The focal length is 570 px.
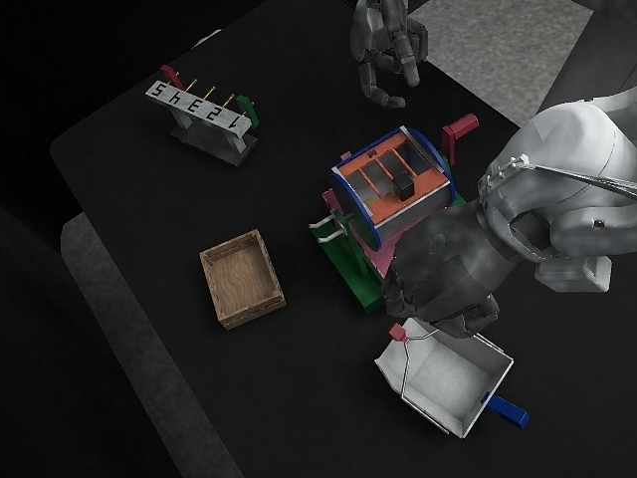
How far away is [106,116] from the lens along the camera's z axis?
103.3 cm

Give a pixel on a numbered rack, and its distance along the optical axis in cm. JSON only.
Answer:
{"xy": [225, 138], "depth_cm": 93.6}

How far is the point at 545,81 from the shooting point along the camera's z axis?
184.4 centimetres

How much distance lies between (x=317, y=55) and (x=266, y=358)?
0.550 m

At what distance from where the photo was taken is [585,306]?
69.5 centimetres

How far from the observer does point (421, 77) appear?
0.930 metres

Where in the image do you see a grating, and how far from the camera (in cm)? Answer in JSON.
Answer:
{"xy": [430, 179], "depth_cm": 64.4}

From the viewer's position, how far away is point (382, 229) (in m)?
0.649

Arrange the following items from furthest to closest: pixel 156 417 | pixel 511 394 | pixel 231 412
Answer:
pixel 156 417 → pixel 231 412 → pixel 511 394

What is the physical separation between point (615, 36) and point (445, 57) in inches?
44.82

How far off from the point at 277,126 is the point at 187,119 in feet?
0.502

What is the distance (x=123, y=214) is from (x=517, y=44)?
1.565 meters

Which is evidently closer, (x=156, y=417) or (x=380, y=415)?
(x=380, y=415)

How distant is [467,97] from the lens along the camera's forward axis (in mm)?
891

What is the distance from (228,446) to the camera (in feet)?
2.290

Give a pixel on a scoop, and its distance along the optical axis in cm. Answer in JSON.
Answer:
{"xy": [436, 374], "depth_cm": 68.6}

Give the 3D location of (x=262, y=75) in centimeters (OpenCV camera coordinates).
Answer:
(-9.9, -28.9, 100.6)

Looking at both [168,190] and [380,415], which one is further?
[168,190]

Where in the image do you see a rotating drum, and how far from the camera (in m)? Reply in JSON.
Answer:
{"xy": [337, 255], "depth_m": 0.767}

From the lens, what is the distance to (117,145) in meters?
0.990

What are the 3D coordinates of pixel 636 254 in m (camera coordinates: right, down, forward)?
(0.401, 0.019, 0.714)

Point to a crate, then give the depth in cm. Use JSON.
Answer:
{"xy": [239, 284], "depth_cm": 79.9}
